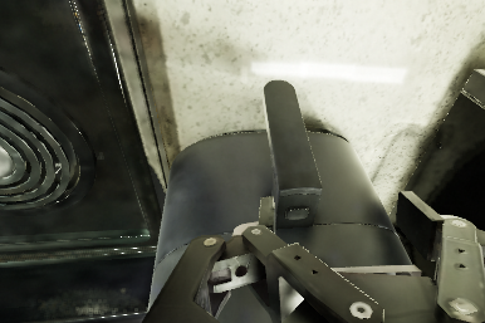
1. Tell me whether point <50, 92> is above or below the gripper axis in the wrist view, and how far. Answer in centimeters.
up by 6.4
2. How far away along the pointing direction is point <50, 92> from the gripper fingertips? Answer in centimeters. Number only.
8.9
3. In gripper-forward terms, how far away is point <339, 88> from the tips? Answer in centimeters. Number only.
18.8
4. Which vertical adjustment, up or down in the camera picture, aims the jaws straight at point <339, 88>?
up
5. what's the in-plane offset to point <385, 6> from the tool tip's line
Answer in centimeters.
right by 7.5, then up by 14.5
